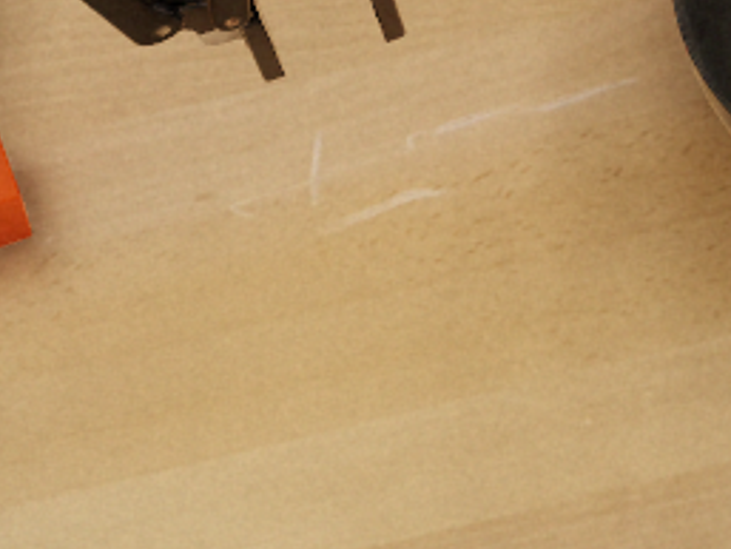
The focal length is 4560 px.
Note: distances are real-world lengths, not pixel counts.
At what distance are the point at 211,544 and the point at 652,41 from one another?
0.23 metres

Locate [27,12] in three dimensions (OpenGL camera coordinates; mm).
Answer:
(-112, 86, -1506)

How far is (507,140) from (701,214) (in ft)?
0.22

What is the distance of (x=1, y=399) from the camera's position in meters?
1.44

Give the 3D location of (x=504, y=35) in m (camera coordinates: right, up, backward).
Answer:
(0.046, 0.078, -1.490)

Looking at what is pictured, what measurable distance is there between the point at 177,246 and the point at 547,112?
0.13 meters

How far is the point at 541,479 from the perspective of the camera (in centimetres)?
141.2

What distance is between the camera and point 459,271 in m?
1.45

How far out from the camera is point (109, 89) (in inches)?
58.64

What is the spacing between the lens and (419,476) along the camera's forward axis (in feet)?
4.64

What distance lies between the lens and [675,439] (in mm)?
1416

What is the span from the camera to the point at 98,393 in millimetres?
1436

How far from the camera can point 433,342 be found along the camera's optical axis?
4.715 feet

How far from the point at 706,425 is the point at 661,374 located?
2.3 cm

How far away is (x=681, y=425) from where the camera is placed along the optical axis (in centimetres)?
141.8

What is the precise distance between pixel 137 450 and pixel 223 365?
3.9cm

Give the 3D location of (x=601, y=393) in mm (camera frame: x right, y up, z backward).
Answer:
(74, -37, -1425)
